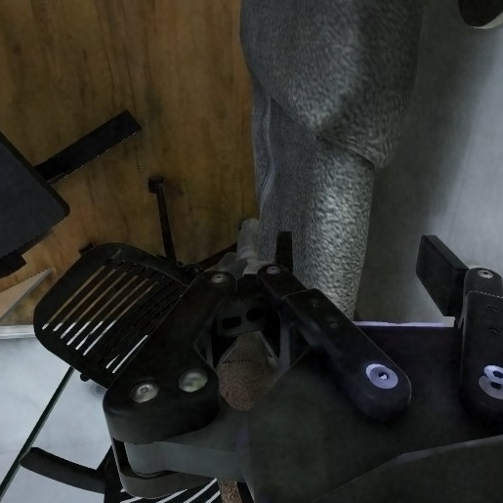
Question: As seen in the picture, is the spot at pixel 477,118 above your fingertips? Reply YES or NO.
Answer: YES

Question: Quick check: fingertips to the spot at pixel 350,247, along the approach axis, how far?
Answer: 0.5 in

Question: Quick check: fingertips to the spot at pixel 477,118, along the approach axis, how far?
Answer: 1.5 in

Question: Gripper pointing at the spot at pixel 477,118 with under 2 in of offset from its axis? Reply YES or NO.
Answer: NO

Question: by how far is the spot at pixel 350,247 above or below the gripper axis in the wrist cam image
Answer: Down: 0.3 in

